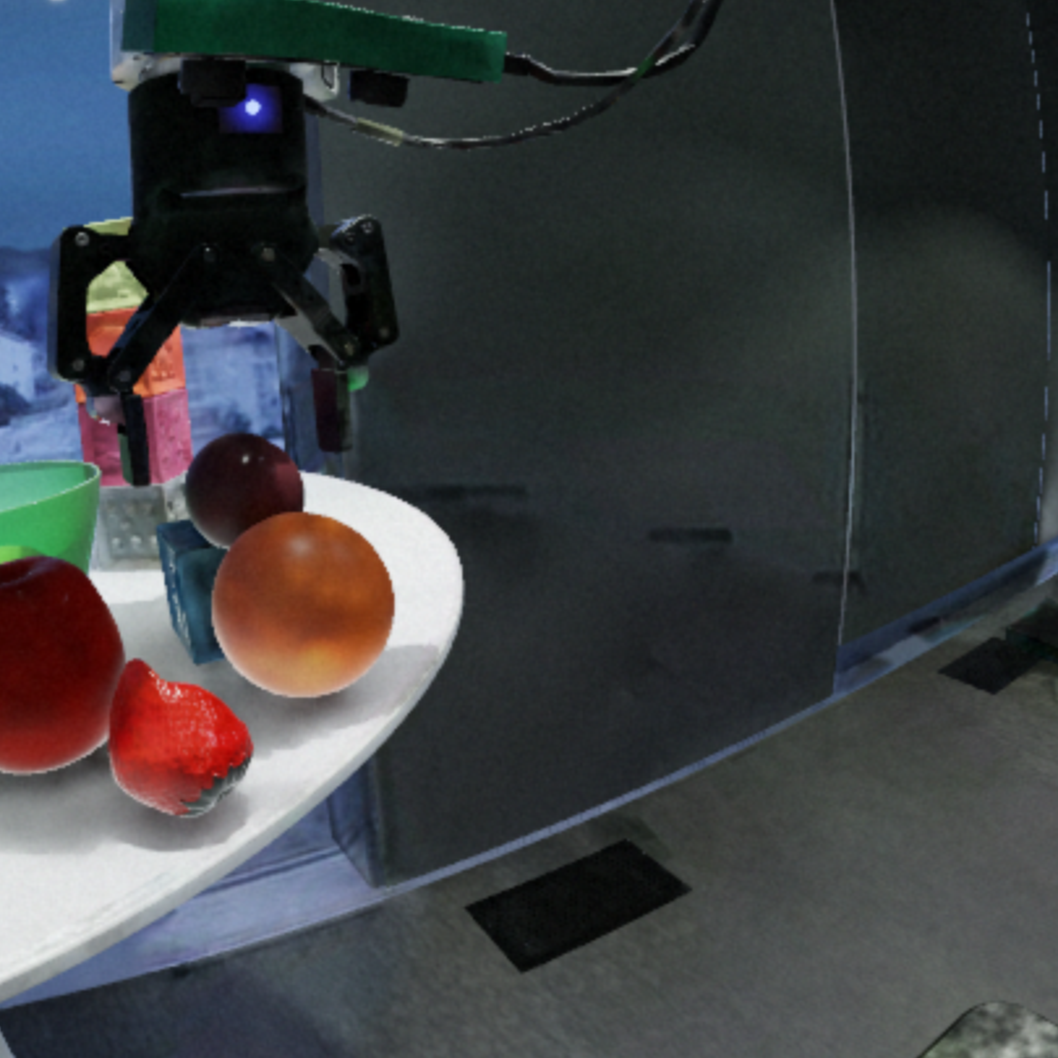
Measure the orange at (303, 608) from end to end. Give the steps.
Physical size ≈ 7.0 cm
Edges: (303, 512), (303, 697)
Size in pixels = 697 - 512 = 185 px
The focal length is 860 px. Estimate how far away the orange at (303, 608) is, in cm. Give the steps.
Depth = focal length × physical size / size in pixels = 860 × 7.0 / 185 = 32.5 cm
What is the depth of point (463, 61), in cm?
27.7
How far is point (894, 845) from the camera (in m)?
1.69
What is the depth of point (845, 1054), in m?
1.16
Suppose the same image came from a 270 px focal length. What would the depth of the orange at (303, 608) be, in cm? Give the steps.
Depth = focal length × physical size / size in pixels = 270 × 7.0 / 185 = 10.2 cm
